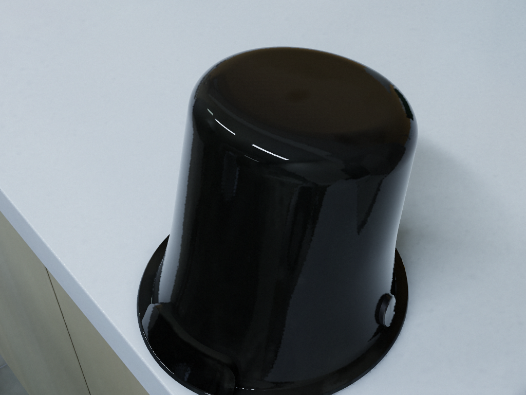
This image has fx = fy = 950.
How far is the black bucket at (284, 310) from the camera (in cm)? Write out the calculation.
Physical span: about 13.0 cm
Opposite edges: (173, 216), (398, 229)
Apparent span = sqrt((398 - 173)^2 + (229 - 216)^2) = 225 px
Depth = focal length * physical span / apparent span = 950 * 13.0 / 225 = 54.9 cm
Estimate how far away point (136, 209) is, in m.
0.672
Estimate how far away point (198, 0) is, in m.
0.844
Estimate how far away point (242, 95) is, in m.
0.514
